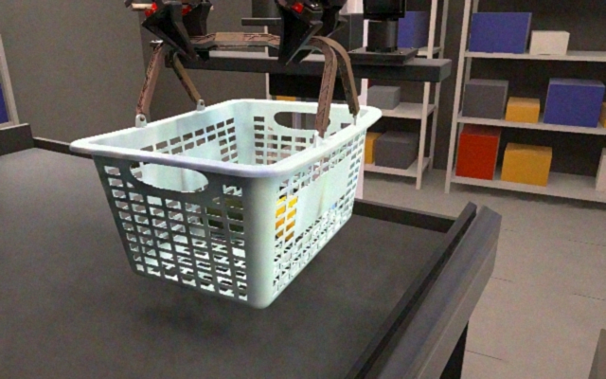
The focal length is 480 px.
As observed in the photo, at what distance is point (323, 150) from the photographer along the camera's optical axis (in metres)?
0.56

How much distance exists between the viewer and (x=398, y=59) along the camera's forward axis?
3.010 ft

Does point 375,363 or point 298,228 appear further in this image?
point 298,228

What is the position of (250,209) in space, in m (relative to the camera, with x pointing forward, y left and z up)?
(0.513, 0.057, -0.022)

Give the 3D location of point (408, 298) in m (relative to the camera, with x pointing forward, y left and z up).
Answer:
(0.560, -0.124, -0.128)

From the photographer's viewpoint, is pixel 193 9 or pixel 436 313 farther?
pixel 193 9

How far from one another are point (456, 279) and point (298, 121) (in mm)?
825

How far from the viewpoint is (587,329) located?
190.7 cm

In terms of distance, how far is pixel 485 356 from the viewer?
175.5 centimetres

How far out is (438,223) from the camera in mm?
895

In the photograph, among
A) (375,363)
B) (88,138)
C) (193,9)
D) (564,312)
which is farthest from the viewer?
(564,312)

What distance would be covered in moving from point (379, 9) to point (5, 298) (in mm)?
794

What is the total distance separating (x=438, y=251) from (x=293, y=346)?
0.797 ft

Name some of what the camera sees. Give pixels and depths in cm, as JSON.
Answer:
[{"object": "light blue basket", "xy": [202, 161], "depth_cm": 49.9}]

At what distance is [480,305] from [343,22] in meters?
1.76

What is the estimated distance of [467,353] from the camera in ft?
5.81

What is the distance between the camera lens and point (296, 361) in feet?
1.86

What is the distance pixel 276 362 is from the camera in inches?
22.26
